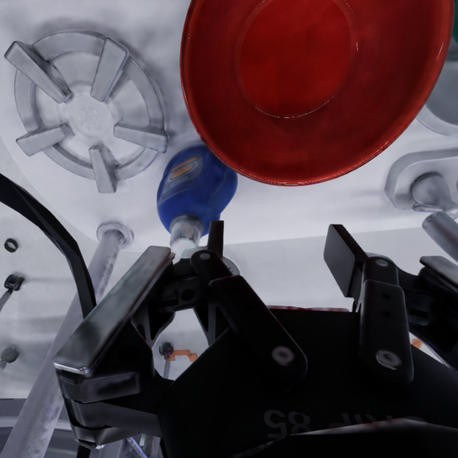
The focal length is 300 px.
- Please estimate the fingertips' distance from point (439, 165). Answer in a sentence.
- That's about 21.9 centimeters.
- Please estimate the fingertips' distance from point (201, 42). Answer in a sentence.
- That's about 12.9 centimeters.
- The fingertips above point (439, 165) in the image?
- No.
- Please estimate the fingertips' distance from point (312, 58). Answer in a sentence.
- That's about 14.5 centimeters.
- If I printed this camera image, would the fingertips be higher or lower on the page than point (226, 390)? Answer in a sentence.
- The fingertips are higher in the camera image.
